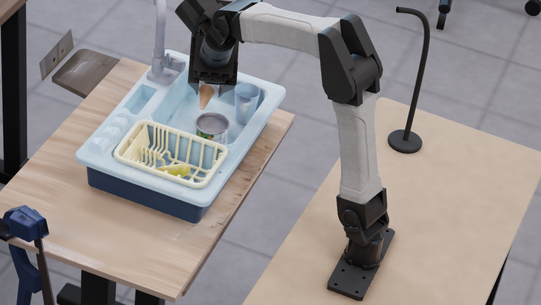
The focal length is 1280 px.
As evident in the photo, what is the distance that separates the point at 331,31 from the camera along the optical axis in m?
2.092

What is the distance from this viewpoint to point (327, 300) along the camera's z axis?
2250mm

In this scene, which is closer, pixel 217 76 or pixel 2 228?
pixel 2 228

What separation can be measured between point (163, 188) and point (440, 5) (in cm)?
212.2

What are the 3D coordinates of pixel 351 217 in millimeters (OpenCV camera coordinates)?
(142, 115, 2244)

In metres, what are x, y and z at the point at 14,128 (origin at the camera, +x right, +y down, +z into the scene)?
(-0.655, -0.062, 3.261)

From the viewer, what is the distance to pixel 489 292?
2314 millimetres

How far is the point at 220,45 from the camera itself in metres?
2.285

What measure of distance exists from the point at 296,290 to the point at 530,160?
0.654m

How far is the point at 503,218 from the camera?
2478mm

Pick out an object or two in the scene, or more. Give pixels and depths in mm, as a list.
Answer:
- gray toy faucet knob [167,63]: 2472 mm
- gray toy faucet spout [162,13]: 2426 mm
- blue cup [246,110]: 2495 mm
- yellow dish rack [126,149]: 2358 mm
- blue clamp [19,219]: 2178 mm

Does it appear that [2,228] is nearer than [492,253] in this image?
Yes

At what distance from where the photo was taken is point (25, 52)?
3.143 meters

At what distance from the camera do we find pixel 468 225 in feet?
8.040

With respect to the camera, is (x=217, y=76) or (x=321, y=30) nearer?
(x=321, y=30)

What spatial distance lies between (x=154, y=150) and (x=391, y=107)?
58.6cm

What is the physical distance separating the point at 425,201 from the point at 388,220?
0.214 meters

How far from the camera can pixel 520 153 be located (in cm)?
264.3
